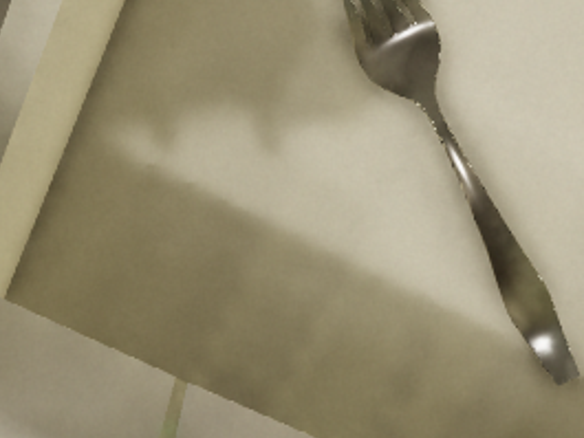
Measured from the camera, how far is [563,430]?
1.172 ft

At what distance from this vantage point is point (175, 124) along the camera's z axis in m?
0.31

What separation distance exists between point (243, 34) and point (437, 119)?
0.08 metres

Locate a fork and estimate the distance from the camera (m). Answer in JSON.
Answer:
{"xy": [411, 60], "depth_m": 0.303}

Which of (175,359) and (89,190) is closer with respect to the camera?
(89,190)

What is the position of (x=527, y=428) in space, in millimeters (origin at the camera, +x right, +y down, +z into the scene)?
(107, 96, 357)

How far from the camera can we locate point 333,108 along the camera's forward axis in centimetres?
31.2

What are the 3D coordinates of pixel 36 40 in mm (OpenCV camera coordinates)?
(-68, -47, 208)

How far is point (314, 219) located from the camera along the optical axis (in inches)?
12.81

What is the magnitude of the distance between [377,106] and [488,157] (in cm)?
4.9

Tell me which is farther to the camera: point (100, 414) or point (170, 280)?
point (170, 280)

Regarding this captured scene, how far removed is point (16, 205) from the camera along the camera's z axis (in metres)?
0.27

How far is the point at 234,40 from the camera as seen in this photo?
30.4cm

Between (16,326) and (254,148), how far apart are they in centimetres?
14.8

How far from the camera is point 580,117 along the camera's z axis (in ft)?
1.03

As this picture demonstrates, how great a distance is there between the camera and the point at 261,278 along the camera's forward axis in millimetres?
333

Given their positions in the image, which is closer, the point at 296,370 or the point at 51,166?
the point at 51,166

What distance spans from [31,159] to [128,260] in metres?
0.08
